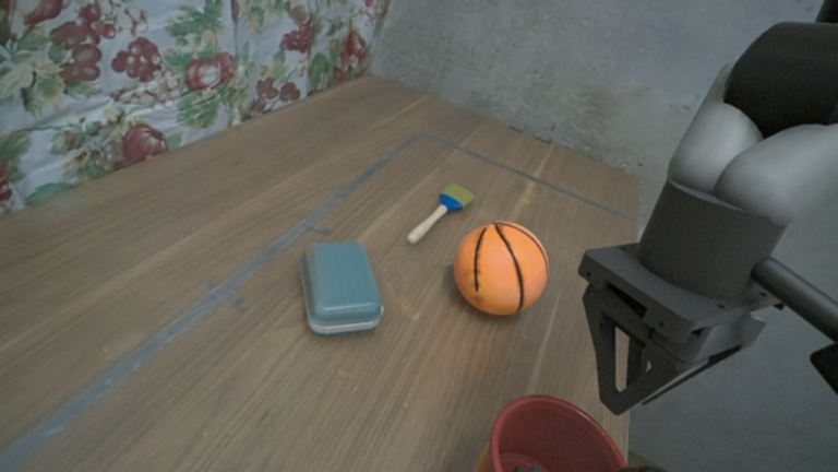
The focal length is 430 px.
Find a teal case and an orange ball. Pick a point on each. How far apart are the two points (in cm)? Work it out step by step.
Teal case: at (337, 276), depth ≈ 47.9 cm
Orange ball: at (515, 268), depth ≈ 48.5 cm
Difference across the image ≈ 20.0 cm
Depth difference = 48.5 - 47.9 = 0.6 cm
Straight-line distance = √(difference across the image² + depth difference²) = √(20.0² + 0.6²) = 20.0 cm
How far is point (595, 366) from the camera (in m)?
0.529
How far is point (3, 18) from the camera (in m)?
0.438
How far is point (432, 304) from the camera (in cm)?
54.9
